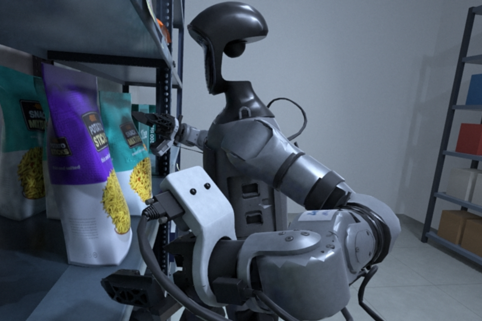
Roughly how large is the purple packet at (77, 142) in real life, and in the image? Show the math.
True span ≈ 27.7 cm
Endpoints: (60, 67), (105, 267)
Span in the image = √((105 − 60)² + (267 − 67)²) = 205 px
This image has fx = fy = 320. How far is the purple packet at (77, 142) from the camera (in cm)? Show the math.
Depth = focal length × true span / span in the image = 320 × 27.7 / 205 = 43.2 cm
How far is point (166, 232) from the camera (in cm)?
113.2
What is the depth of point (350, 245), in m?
0.245
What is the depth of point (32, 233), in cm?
56.1
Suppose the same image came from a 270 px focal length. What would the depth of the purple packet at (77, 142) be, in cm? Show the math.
Depth = focal length × true span / span in the image = 270 × 27.7 / 205 = 36.5 cm
